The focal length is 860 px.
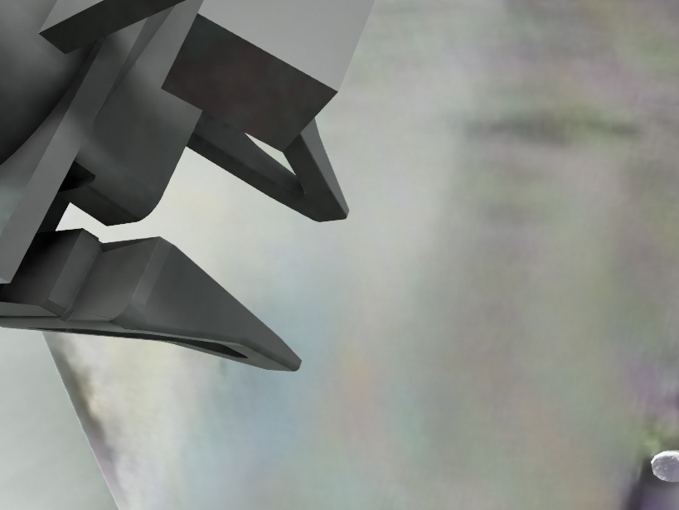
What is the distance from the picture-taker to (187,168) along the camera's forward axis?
1.628ft

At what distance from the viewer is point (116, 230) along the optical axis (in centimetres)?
53.5

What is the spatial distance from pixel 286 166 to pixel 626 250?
19.6 cm

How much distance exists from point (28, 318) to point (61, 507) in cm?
98.1

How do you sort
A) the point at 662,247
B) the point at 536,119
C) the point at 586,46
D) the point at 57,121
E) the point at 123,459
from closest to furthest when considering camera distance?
the point at 57,121, the point at 586,46, the point at 536,119, the point at 662,247, the point at 123,459

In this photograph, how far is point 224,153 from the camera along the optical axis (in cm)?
25.6

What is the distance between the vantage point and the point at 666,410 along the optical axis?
1.801ft

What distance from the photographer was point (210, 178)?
19.60 inches

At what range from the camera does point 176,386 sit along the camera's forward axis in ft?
2.029

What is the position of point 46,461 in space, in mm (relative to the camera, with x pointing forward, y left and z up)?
(1151, 396, -278)

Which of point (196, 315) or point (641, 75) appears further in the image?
point (641, 75)

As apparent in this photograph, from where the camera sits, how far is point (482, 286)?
0.512 m

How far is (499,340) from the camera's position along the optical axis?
1.759ft

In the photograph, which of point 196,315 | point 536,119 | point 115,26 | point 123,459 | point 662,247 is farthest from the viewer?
point 123,459

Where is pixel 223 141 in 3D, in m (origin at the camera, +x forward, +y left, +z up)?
(0.256, 0.035, 0.034)

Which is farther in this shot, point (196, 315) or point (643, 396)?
point (643, 396)

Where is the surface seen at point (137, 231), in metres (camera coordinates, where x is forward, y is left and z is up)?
(0.533, 0.126, 0.014)

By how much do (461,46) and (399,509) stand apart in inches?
15.20

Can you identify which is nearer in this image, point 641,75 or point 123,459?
point 641,75

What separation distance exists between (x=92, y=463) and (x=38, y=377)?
210mm

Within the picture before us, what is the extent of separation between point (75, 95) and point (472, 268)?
36.0 cm

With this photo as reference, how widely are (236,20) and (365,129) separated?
0.344m

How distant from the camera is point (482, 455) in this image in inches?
23.90
